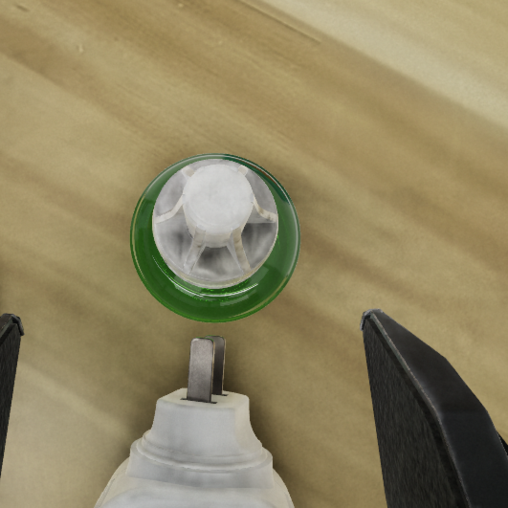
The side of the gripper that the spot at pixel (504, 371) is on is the right.
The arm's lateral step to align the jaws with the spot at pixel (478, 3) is 9 centimetres to the right.
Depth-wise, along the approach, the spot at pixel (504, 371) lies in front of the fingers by 3 centimetres.
